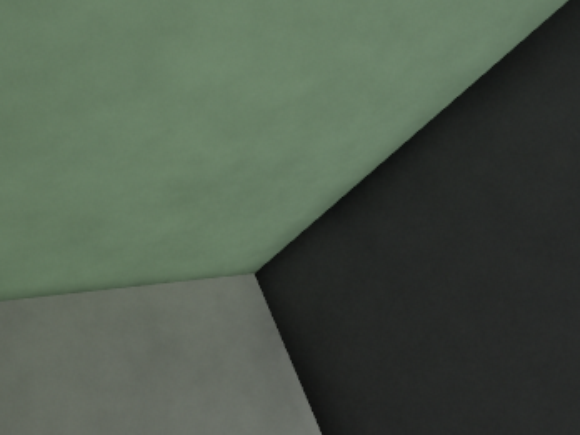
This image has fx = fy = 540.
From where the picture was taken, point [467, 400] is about 96.9 centimetres away.
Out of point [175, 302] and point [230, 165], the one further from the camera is point [175, 302].
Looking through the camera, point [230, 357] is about 118.1 centimetres away.
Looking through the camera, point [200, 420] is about 106.3 centimetres away.
